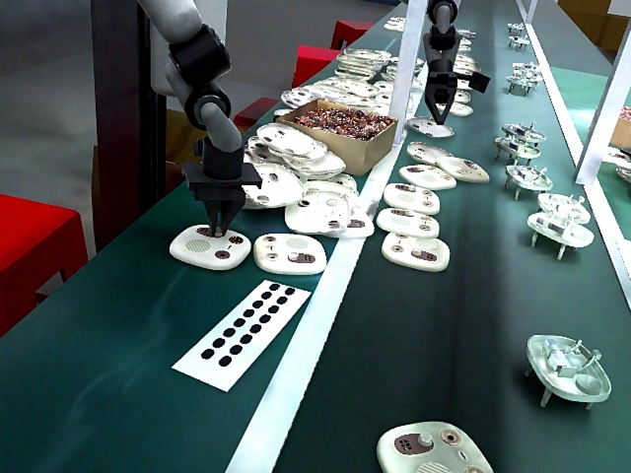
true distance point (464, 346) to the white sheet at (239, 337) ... 0.285m.
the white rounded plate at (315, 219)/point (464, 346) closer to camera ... Point (464, 346).
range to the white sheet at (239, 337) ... 0.713m.
